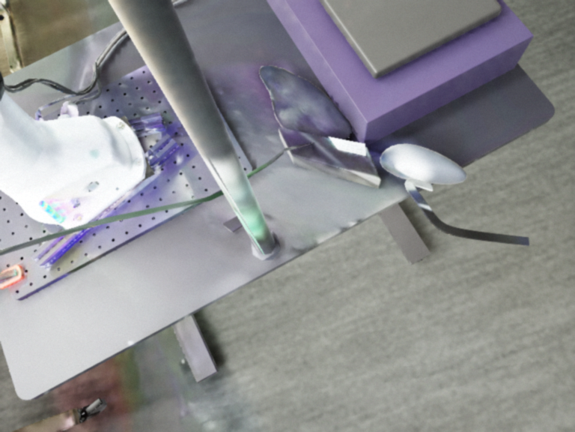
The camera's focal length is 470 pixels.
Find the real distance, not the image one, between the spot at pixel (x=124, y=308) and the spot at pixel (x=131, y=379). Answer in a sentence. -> From the spot at pixel (x=124, y=308) to the spot at pixel (x=131, y=379) it is 0.95 meters.
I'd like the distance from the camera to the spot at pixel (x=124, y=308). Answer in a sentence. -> In this image, the depth of the spot at pixel (x=124, y=308) is roughly 0.78 meters.
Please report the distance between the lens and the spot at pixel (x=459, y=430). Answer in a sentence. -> The estimated depth of the spot at pixel (x=459, y=430) from the camera is 1.47 meters.
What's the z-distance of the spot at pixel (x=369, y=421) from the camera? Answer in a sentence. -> The spot at pixel (x=369, y=421) is at a depth of 1.50 meters.
